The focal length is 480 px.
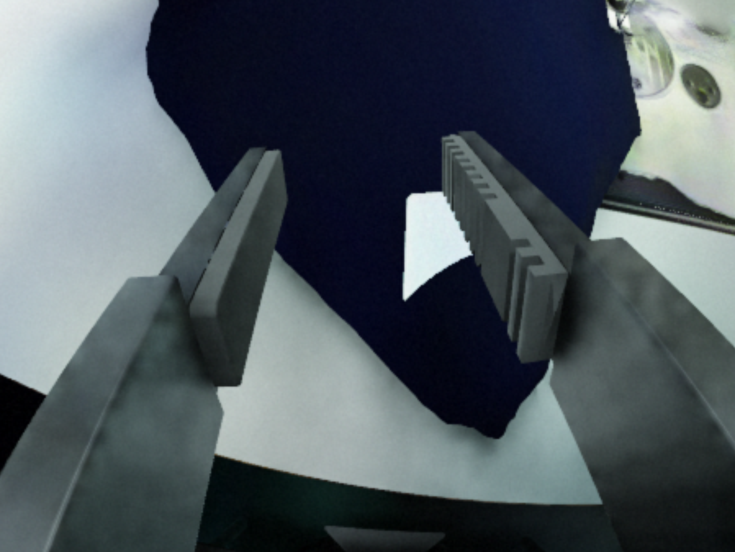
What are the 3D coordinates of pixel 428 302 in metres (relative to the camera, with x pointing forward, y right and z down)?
(0.143, 0.018, 0.008)

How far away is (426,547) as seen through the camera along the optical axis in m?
0.681

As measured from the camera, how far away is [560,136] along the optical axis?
0.159 metres

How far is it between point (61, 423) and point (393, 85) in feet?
0.534

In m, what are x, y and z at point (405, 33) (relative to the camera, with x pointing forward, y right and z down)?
(0.172, 0.015, -0.096)

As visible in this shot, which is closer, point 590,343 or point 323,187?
point 590,343

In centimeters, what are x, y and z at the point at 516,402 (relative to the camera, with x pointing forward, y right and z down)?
(13.6, 4.4, 3.8)

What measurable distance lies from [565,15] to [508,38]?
3.7cm

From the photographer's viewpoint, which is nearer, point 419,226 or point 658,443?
point 658,443

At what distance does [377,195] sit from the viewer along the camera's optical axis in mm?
154

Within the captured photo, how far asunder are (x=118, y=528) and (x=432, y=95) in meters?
0.165

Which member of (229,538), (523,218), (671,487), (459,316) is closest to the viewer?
(671,487)

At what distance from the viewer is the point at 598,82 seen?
6.56 inches

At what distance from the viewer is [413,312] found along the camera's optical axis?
0.143 metres

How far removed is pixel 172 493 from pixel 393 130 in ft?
0.474

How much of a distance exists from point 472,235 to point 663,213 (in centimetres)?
13.1

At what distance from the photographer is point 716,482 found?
0.023 metres

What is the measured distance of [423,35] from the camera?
17.1 cm

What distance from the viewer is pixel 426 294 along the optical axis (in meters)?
0.144

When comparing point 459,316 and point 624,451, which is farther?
point 459,316

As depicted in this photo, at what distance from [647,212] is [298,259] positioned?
0.427 ft

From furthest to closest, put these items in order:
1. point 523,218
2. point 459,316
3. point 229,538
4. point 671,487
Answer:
1. point 229,538
2. point 459,316
3. point 523,218
4. point 671,487

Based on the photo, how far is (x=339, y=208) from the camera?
0.154m
